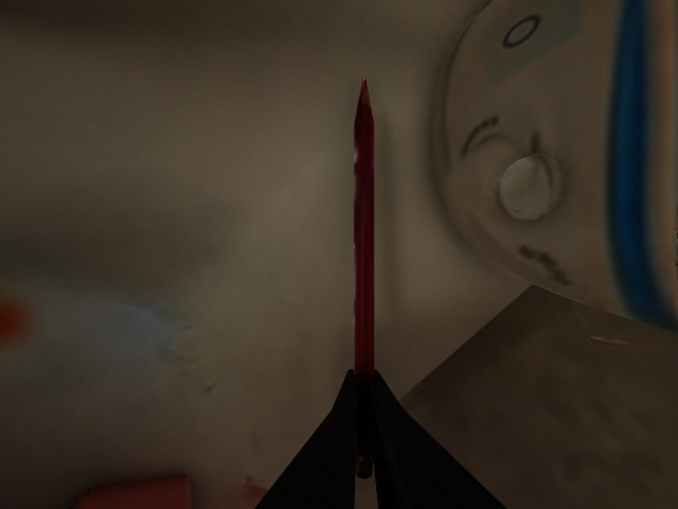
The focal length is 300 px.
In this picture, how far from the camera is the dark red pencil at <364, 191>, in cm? Approx. 11.8 cm.
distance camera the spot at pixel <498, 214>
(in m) Approx. 0.141 m.
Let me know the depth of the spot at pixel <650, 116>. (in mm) Approx. 79 mm.
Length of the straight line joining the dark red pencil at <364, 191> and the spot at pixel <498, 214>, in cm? Approx. 7.0 cm.
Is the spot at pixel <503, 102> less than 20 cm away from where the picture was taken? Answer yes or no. Yes.
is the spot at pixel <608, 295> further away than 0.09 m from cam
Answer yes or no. Yes.
